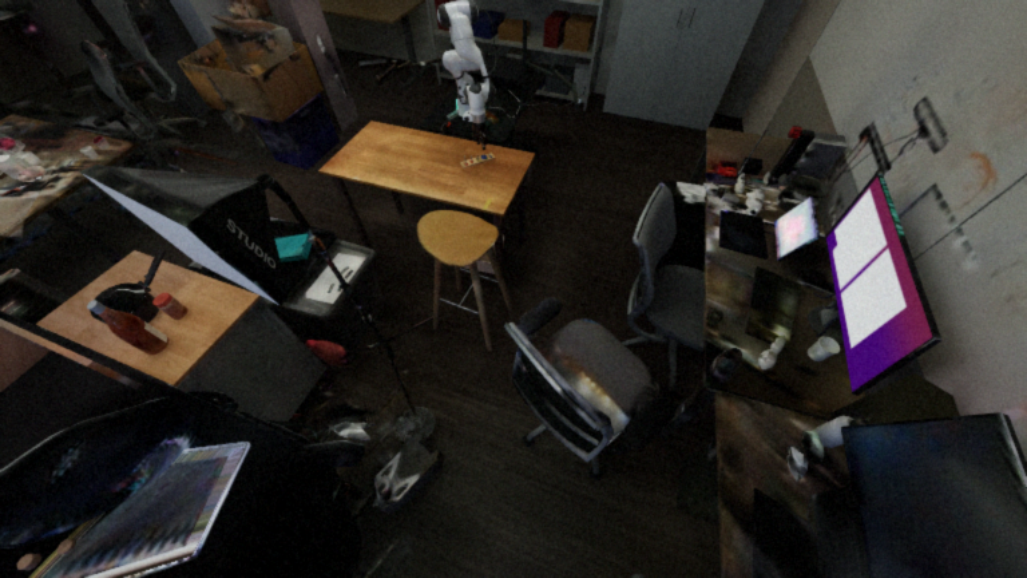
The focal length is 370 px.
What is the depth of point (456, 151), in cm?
238.7
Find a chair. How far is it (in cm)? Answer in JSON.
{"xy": [585, 368], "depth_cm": 170.3}
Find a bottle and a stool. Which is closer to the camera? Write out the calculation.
Bottle: pixel (146, 336), depth ≈ 130.9 cm
Stool: pixel (458, 240), depth ≈ 189.7 cm
Depths: 130.9 < 189.7
Closer to the camera: bottle
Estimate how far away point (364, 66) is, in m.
2.34
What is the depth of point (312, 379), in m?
2.02
